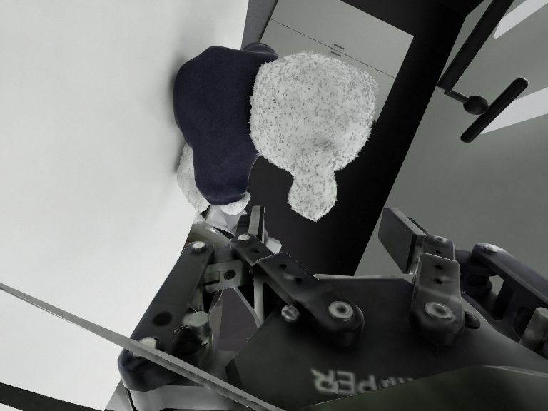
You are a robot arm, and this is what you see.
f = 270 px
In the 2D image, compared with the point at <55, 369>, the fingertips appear higher.
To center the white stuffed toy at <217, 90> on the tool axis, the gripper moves 7.8 centimetres to the left and 7.4 centimetres up.
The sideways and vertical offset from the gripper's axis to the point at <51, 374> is 26.6 centimetres to the left and 20.4 centimetres down.
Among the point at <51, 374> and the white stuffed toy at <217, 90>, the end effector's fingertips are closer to the white stuffed toy.
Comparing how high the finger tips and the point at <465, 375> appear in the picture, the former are higher.
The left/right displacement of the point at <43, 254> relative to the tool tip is 19.8 centimetres to the left.
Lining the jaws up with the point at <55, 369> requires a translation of 26.5 centimetres to the left and 20.2 centimetres down.
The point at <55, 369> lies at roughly 28.7 centimetres from the camera.
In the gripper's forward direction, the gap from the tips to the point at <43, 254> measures 1.2 centimetres.
